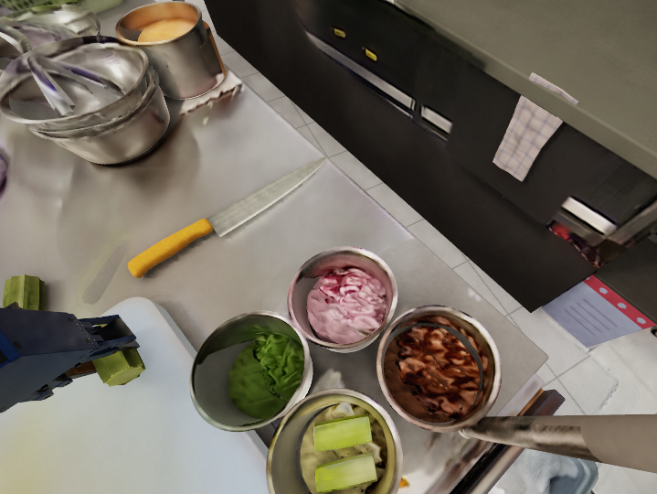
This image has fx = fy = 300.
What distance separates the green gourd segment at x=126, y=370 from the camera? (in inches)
14.3 inches

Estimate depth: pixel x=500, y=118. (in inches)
34.3 inches

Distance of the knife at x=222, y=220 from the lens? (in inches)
21.1 inches

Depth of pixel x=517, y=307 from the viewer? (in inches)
47.3 inches

